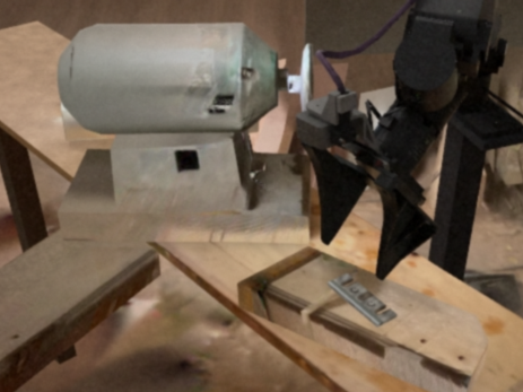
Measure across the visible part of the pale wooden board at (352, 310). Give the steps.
Actual span ~ 27.1 cm
Edge pixels: (260, 271), (483, 366)
Span in the image = sqrt((483 - 260)**2 + (366 - 271)**2) = 242 px
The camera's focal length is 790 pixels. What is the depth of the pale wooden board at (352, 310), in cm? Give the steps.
Depth = focal length * actual span / span in the image = 790 * 27.1 / 242 = 88.5 cm
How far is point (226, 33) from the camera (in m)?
0.876
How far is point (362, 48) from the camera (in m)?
0.782
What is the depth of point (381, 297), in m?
0.870
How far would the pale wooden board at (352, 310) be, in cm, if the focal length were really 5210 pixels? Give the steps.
Depth = focal length * actual span / span in the image = 5210 * 27.1 / 242 = 583.4 cm
